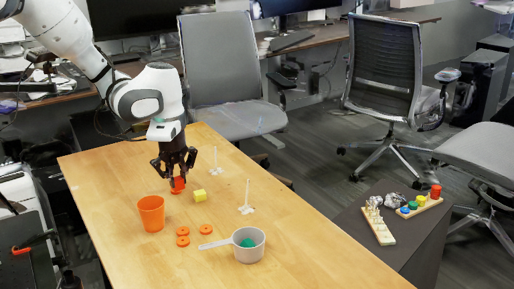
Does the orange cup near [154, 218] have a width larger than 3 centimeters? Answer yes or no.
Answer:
yes
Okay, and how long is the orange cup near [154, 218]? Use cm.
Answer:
10 centimeters
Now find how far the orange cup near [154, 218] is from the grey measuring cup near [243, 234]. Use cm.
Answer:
25 centimeters
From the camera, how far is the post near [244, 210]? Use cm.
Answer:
129 centimeters
